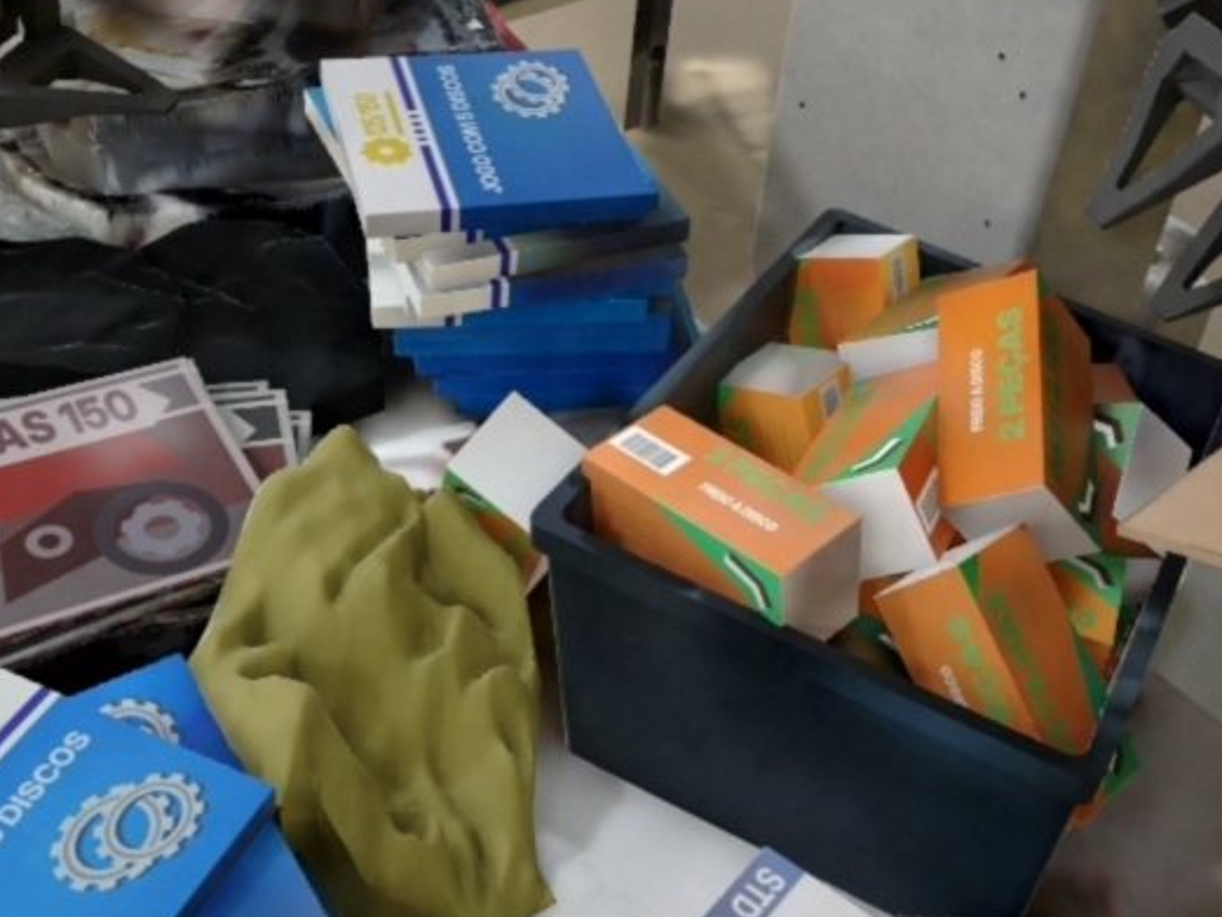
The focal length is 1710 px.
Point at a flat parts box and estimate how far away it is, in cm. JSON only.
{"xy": [418, 113], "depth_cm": 77.4}
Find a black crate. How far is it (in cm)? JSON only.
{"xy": [730, 744], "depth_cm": 65.8}
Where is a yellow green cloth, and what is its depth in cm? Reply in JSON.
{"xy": [348, 674], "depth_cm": 64.4}
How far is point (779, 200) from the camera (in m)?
0.994
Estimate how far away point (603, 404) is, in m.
0.841
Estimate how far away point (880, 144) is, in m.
0.918
